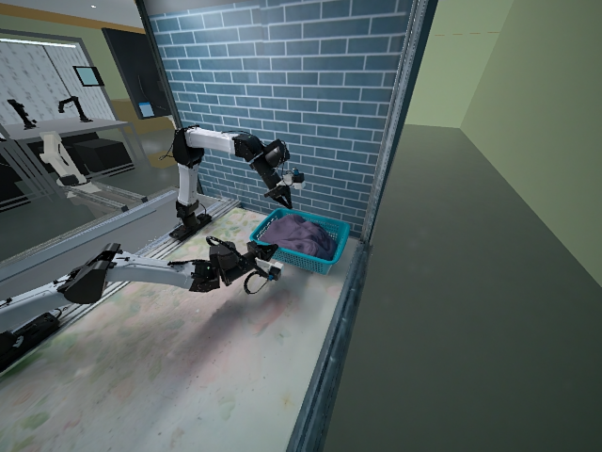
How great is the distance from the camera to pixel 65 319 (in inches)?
24.46

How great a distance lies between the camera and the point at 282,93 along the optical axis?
0.780 metres

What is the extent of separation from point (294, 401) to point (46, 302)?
616mm

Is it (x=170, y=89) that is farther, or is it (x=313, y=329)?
(x=170, y=89)

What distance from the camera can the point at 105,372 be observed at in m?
0.512

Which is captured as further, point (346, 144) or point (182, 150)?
point (346, 144)

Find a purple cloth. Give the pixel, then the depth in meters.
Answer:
(297, 236), 0.786 meters

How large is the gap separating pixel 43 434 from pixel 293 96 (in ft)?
3.624

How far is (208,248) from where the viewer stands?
2.898ft

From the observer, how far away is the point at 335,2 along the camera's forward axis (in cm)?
58.6

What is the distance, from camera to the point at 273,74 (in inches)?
29.81

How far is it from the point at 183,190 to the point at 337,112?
67.1 cm

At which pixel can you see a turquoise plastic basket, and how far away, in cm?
[344, 226], 85.9 cm

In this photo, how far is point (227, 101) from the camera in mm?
892

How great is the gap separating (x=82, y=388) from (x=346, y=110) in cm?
107.4

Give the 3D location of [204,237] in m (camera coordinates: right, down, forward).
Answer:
(-0.444, 0.054, 0.940)

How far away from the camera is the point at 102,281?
1.516 feet

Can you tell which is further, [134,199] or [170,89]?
[134,199]

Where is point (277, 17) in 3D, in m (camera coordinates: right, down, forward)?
(-0.078, -0.674, 0.660)
